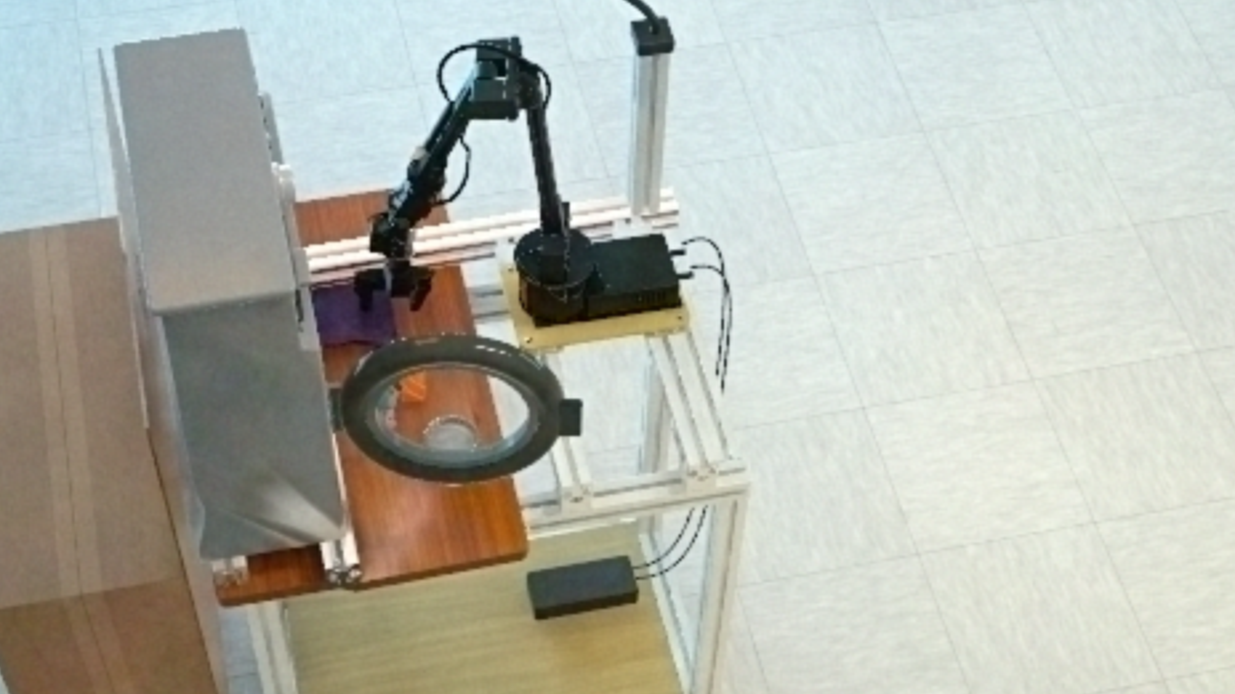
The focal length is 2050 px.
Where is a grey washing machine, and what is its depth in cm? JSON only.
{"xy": [216, 174], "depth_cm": 207.8}
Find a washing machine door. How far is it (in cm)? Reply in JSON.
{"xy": [496, 394], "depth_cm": 223.1}
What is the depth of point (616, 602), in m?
3.07
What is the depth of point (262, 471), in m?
2.22
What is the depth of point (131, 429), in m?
2.68
